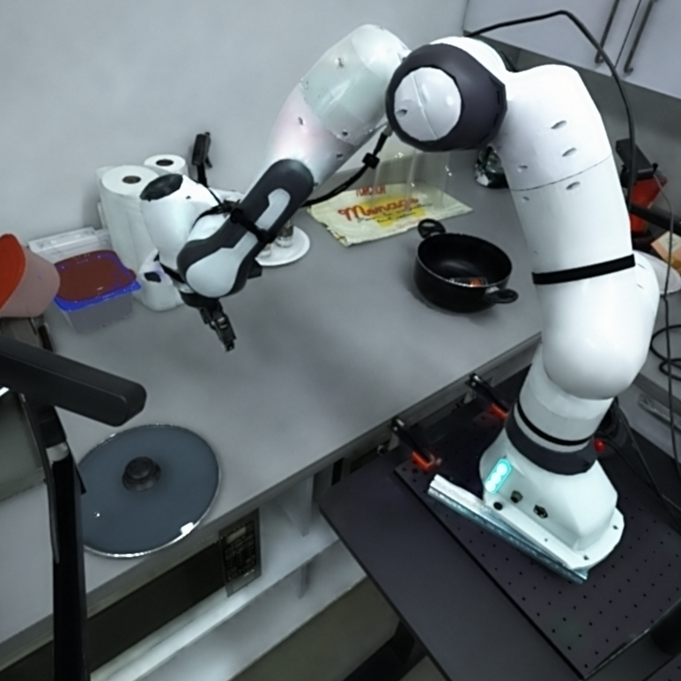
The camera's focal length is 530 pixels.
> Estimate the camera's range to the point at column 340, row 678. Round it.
around 154 cm
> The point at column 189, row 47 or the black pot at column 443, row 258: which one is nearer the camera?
the point at column 189, row 47
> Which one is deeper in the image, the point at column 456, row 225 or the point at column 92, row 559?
the point at column 456, row 225
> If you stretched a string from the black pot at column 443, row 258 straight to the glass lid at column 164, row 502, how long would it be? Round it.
around 96 cm
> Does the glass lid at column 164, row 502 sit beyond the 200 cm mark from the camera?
no
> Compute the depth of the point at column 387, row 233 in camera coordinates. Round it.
around 158 cm
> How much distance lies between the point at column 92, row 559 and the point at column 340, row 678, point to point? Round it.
around 102 cm
